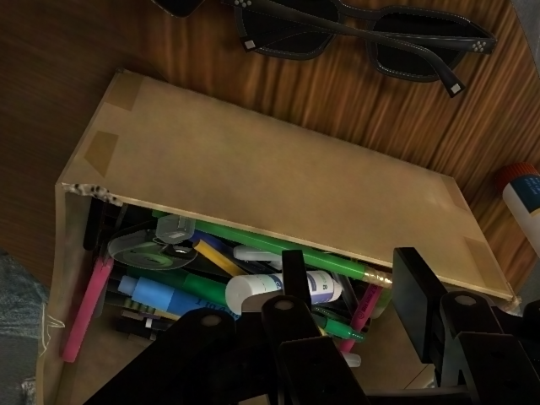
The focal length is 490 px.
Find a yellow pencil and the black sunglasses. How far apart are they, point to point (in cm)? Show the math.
Yellow pencil: at (210, 254), depth ≈ 28.9 cm
Black sunglasses: at (421, 53), depth ≈ 24.1 cm
Offset across the image ≈ 15.1 cm
Depth offset = 28.9 − 24.1 = 4.8 cm
Total distance = √(offset across the image² + depth offset²) = √(15.1² + 4.8²) = 15.8 cm
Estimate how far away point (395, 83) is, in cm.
29.0
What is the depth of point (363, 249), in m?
0.24
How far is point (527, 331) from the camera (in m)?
0.12
